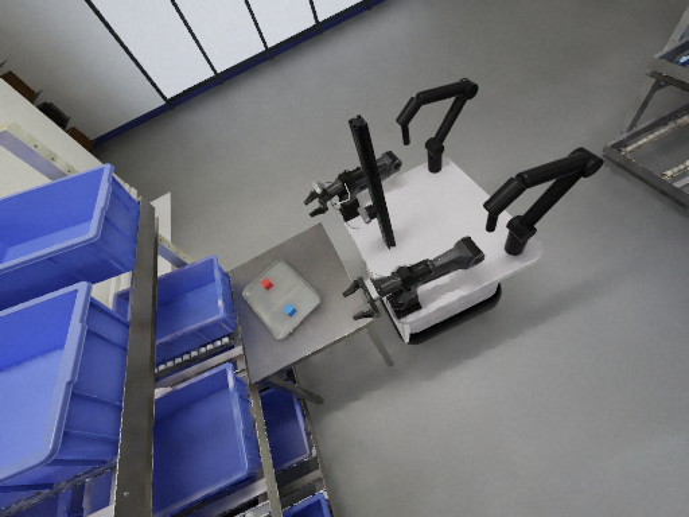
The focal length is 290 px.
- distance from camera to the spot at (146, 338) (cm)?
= 76
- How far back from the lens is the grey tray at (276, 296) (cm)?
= 132
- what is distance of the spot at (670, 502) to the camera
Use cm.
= 120
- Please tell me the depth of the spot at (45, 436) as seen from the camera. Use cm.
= 46
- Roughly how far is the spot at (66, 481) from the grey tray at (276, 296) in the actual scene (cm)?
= 83
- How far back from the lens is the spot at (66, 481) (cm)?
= 57
